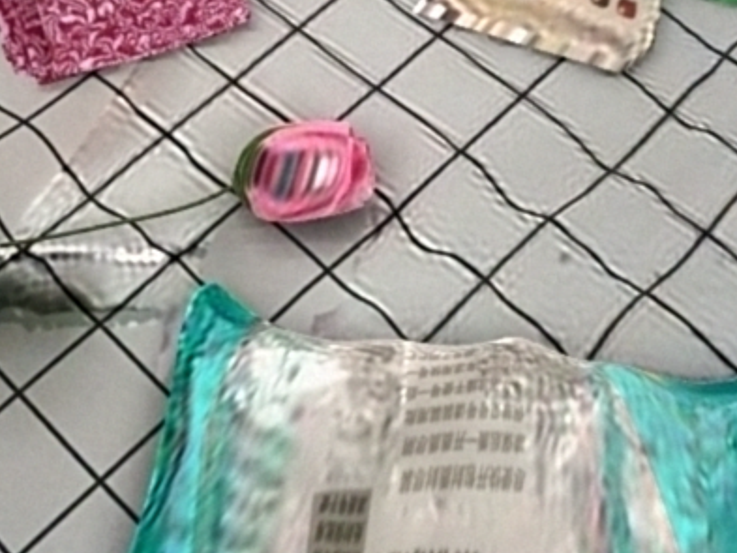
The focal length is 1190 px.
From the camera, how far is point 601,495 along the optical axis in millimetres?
388

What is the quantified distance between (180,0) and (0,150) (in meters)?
0.104

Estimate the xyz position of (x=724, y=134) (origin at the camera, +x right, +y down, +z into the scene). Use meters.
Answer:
(0.146, -0.059, 0.489)

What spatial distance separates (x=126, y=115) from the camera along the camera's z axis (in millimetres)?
501

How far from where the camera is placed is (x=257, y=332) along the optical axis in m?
0.431

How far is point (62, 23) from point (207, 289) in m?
0.153

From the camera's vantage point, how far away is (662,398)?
0.414m

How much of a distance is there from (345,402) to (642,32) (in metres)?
0.219

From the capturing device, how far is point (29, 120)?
0.500 metres

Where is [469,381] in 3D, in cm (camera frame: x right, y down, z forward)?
(3.4, 3.5, 40.6)

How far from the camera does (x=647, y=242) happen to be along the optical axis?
1.531 feet

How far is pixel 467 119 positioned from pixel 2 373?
212mm

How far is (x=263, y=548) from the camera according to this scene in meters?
0.380

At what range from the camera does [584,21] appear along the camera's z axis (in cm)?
51.1
